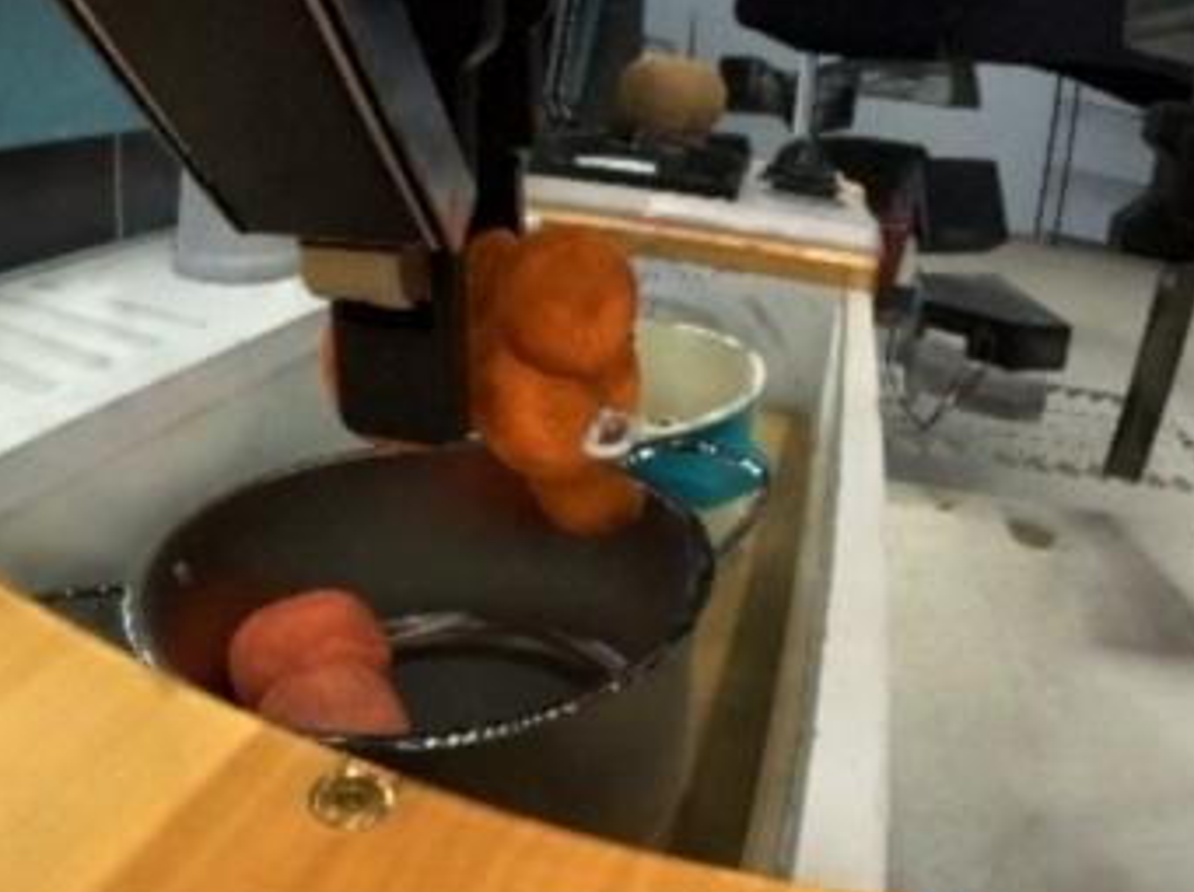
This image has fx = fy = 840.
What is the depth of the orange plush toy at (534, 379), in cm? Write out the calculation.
True size ≈ 2.9 cm
Edges: (469, 381), (640, 378)
Size in the image = √((640 − 469)² + (381 − 378)²) = 171 px
Distance = focal length × true size ÷ size in the image = 840 × 2.9 ÷ 171 = 14.2 cm
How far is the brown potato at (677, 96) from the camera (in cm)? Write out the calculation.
True size ≈ 7.7 cm
Edges: (617, 96), (723, 96)
Size in the image = 723 − 617 = 106 px
Distance = focal length × true size ÷ size in the image = 840 × 7.7 ÷ 106 = 61.0 cm
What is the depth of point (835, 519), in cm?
17.2
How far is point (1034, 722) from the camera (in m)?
0.833
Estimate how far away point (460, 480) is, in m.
0.226
